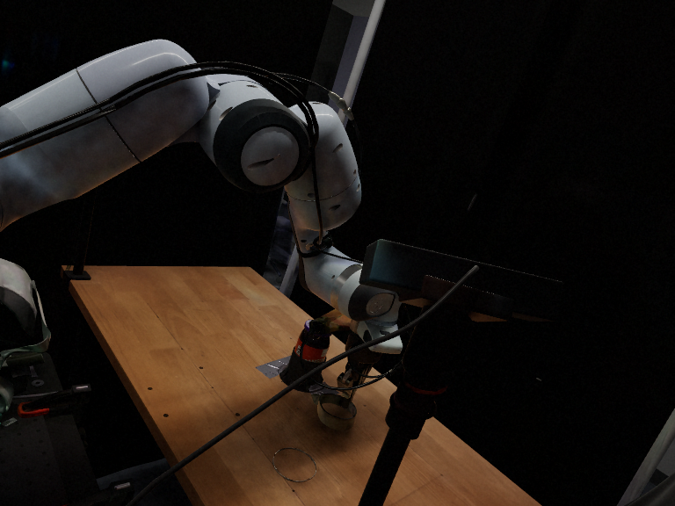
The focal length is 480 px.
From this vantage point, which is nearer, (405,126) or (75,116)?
(75,116)

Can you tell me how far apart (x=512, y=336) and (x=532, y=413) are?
0.196 metres

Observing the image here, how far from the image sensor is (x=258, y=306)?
4.576ft

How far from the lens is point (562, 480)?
116.6 cm

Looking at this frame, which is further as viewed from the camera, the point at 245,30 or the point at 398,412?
the point at 245,30

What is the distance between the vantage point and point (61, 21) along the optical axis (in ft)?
3.550

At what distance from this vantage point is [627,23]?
3.584 feet

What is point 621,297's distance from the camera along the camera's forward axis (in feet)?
3.587

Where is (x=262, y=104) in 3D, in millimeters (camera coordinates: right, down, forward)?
(-81, -160, 510)

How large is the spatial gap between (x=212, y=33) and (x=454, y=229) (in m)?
0.859

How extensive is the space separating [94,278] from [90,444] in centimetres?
70.7

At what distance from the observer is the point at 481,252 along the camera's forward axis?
4.622 feet

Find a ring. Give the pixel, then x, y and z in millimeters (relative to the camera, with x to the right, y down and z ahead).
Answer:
(332, 424), at (-10, 339, 938)

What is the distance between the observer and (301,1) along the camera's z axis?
1.464m

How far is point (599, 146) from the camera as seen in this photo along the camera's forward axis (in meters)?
1.127

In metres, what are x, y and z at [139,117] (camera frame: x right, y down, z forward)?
(-0.200, -0.137, 0.479)

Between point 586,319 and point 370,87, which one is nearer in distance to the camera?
point 586,319

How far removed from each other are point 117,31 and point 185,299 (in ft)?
2.271
